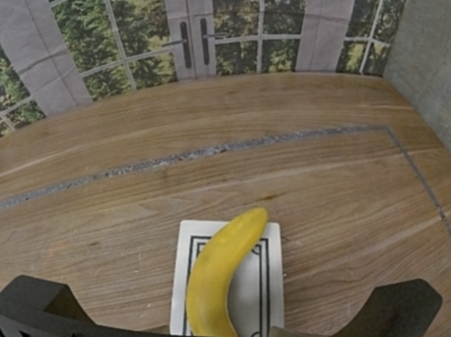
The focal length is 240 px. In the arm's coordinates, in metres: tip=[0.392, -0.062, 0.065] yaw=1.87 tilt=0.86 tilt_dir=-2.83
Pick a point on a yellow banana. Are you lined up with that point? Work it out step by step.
Yellow banana: pixel (213, 273)
Going straight down, the gripper lands at: (220, 331)
Offset right in the image ≈ -0.007 m
Offset up in the image ≈ 0.052 m
Image right, in the arm's axes = (cos(yaw), sin(yaw)) = (cos(1.87), sin(1.87)) = (-0.295, 0.956)
Image up, in the arm's axes = (-sin(yaw), cos(yaw)) = (-0.956, -0.295)
Move = offset right × image right + offset up × image up = -0.007 × (-0.295, 0.956) + 0.052 × (-0.956, -0.295) = (-0.048, -0.022) m
New position = tip + move = (0.392, -0.062) + (-0.048, -0.022) = (0.344, -0.084) m
Length of the move = √((-0.048)² + (-0.022)²) = 0.053 m
Lined up (within 0.02 m)? 0.053 ≥ 0.02, so no
